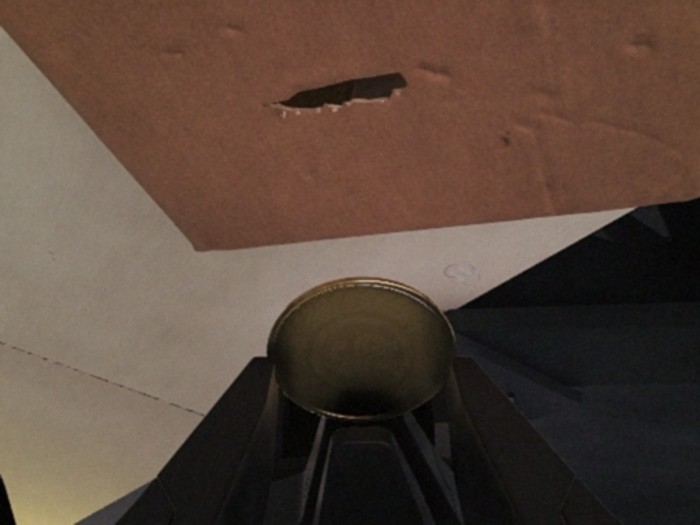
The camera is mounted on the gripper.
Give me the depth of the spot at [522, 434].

Approx. 10.1 centimetres.

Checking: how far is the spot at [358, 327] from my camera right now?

Approx. 11.6 centimetres.

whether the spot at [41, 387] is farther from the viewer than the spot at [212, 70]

Yes.

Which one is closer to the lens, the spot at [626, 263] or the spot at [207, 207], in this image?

The spot at [207, 207].

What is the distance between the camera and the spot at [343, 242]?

Approx. 44.3 centimetres.

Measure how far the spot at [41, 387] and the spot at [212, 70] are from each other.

Approx. 69.4 centimetres.

